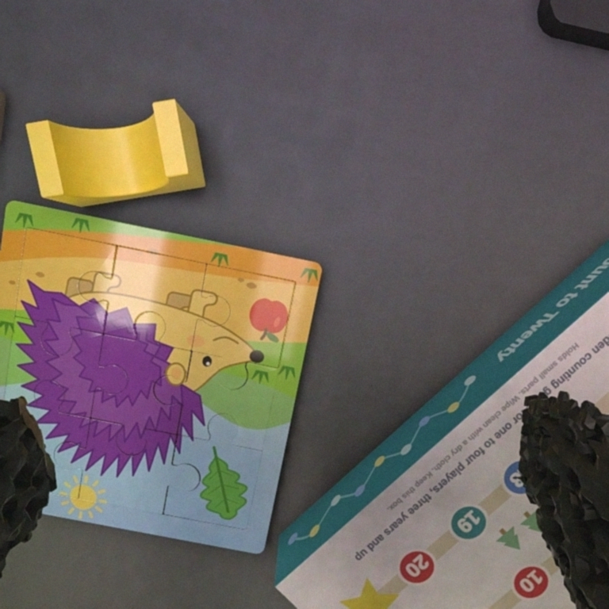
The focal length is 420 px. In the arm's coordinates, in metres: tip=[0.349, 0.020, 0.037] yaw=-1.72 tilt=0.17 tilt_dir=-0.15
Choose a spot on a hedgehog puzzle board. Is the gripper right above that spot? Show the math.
Hedgehog puzzle board: pixel (25, 215)
Spot straight below the gripper: (297, 325)
Error right in the image ≈ -0.121 m
Error up in the image ≈ 0.050 m
Image right, in the arm's axes = (cos(yaw), sin(yaw)) = (cos(-1.72), sin(-1.72)) = (-0.149, -0.989)
Image up, in the arm's axes = (-sin(yaw), cos(yaw)) = (0.989, -0.149)
Move = error right × image right + error up × image up = -0.121 × (-0.149, -0.989) + 0.050 × (0.989, -0.149) = (0.067, 0.112) m
Goal = tip + move = (0.349, 0.020) + (0.067, 0.112) = (0.416, 0.132) m
Distance to move = √(0.067² + 0.112²) = 0.131 m
Lined up (within 0.02 m)? 0.131 ≥ 0.02, so no
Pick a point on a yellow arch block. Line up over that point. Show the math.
Yellow arch block: pixel (176, 163)
Spot straight below the gripper: (297, 325)
Error right in the image ≈ -0.047 m
Error up in the image ≈ 0.067 m
Image right, in the arm's axes = (cos(yaw), sin(yaw)) = (cos(-1.72), sin(-1.72)) = (-0.149, -0.989)
Image up, in the arm's axes = (-sin(yaw), cos(yaw)) = (0.989, -0.149)
Move = error right × image right + error up × image up = -0.047 × (-0.149, -0.989) + 0.067 × (0.989, -0.149) = (0.073, 0.036) m
Goal = tip + move = (0.349, 0.020) + (0.073, 0.036) = (0.422, 0.056) m
Distance to move = √(0.073² + 0.036²) = 0.081 m
Already lined up (within 0.02 m)? 0.081 ≥ 0.02, so no
